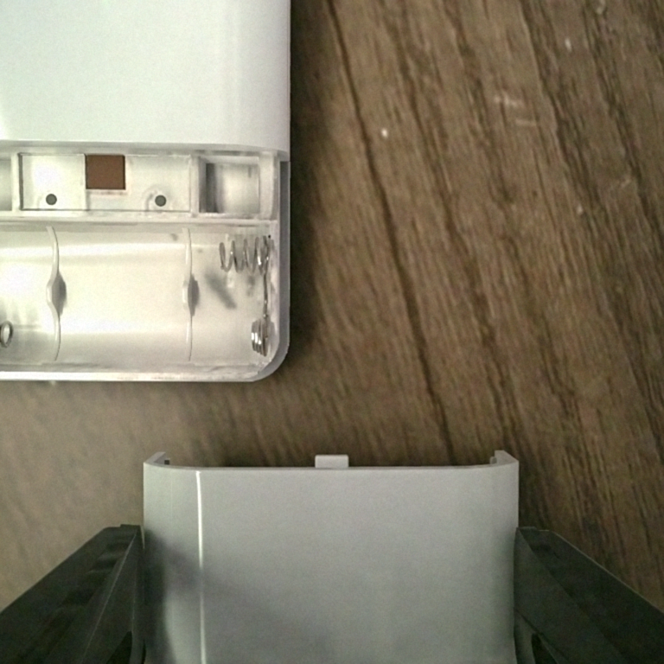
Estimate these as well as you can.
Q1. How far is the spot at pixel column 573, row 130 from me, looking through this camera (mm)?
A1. about 115 millimeters

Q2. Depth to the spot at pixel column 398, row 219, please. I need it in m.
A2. about 0.115 meters

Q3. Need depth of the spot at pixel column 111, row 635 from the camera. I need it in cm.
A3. about 7.9 centimeters

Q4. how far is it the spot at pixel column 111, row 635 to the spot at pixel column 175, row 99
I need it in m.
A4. about 0.070 meters

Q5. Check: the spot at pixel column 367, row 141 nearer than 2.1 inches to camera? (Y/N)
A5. N

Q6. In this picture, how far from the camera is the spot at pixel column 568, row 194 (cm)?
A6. about 11.6 centimeters

